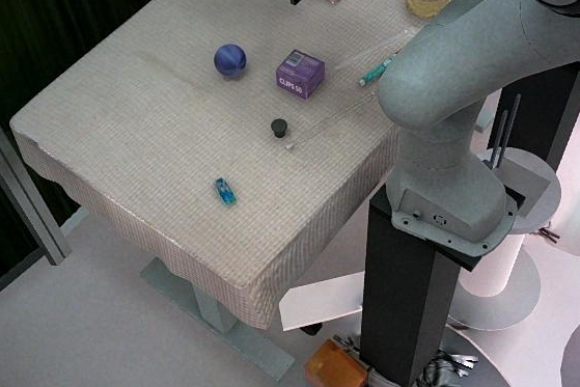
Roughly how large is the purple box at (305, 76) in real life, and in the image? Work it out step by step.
True span ≈ 8.6 cm
Edges: (281, 64), (320, 83)
Span in the image = √((320 − 281)² + (83 − 64)²) = 43 px
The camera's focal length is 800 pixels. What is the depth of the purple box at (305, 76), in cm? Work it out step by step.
Depth = focal length × true span / span in the image = 800 × 8.6 / 43 = 160.0 cm
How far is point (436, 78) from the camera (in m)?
1.02
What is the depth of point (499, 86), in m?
1.02
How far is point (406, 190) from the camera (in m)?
1.29
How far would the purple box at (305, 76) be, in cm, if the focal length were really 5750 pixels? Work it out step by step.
Depth = focal length × true span / span in the image = 5750 × 8.6 / 43 = 1150.0 cm
